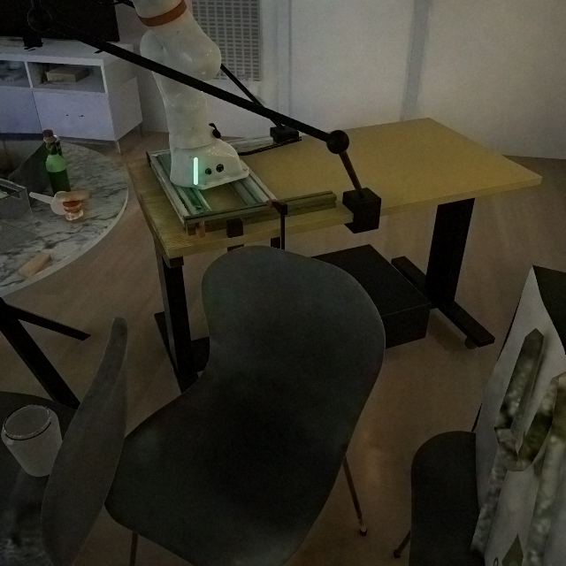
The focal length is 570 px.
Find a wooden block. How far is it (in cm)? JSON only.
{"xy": [43, 259], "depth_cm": 126.5}
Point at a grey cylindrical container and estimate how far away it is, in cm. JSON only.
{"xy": [38, 425], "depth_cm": 119.1}
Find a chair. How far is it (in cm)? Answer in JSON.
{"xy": [293, 390], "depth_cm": 130.8}
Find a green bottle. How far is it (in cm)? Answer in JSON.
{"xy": [59, 164], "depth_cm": 149.7}
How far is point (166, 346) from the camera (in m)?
2.04
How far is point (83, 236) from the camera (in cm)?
137.7
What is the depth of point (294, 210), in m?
1.52
